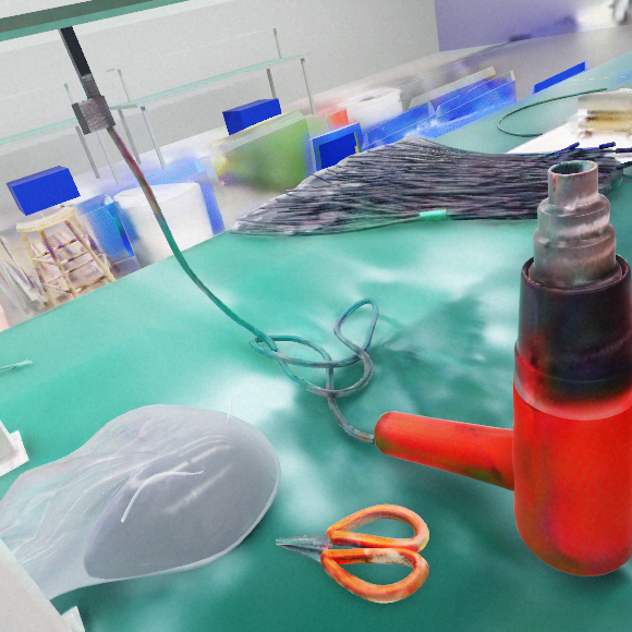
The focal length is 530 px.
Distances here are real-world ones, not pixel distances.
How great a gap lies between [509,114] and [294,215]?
2.427 ft

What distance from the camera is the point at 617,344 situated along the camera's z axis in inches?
10.07

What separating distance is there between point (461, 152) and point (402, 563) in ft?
2.95

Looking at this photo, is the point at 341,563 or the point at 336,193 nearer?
the point at 341,563

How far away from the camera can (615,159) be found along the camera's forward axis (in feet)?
2.89

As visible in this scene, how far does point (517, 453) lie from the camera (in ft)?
1.05

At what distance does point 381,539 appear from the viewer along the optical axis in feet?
1.22

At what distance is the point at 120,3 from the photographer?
343 mm

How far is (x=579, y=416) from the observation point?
0.895 feet

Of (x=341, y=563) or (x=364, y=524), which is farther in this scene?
(x=364, y=524)

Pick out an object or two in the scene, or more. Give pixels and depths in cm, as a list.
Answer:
- orange scissors (395, 555): 36.0 cm
- power cord (97, 120): 44.8 cm
- red heat gun (581, 321): 25.1 cm

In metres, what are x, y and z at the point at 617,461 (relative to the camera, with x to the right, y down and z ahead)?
(0.159, 0.077, 0.285)

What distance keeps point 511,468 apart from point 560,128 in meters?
1.06

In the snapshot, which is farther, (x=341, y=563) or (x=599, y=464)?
(x=341, y=563)

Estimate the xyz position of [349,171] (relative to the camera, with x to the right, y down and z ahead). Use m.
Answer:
(0.067, -0.295, 1.079)

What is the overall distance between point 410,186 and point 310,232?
0.20m

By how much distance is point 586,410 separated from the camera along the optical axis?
10.62 inches

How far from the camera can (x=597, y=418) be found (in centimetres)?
27.1
